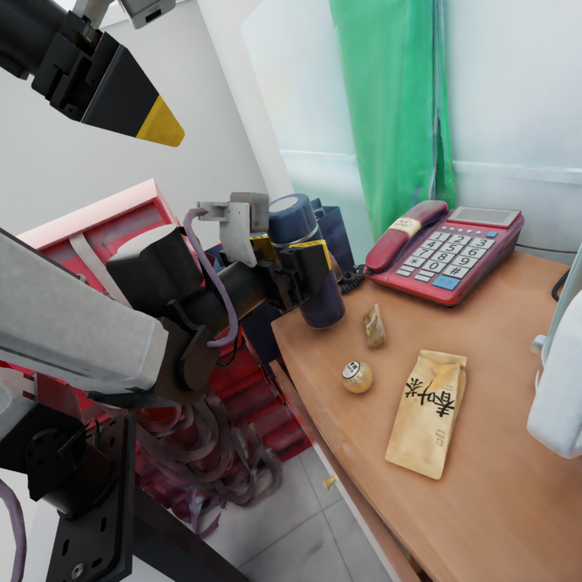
Operator: From the camera's point of view, is the beige tea packet @ 432,436 or the red telephone @ 400,231 farther away?
Robot: the red telephone
Operator: Tell me the distance between the red telephone @ 400,231 and the beige tea packet @ 432,436. [mm]
Robot: ~319 mm
Operator: Estimate how far from the lens point 344,430 is. [mm]
Robot: ~347 mm
Operator: is point 390,536 more distant from the lens than point 291,540
True or false?
Robot: false
Operator: What's the z-distance of the red container @ 243,373 from the camera? [mm]
Robot: ~666 mm
Operator: Of point 228,127 and point 453,541, which has the smaller depth?
Robot: point 453,541
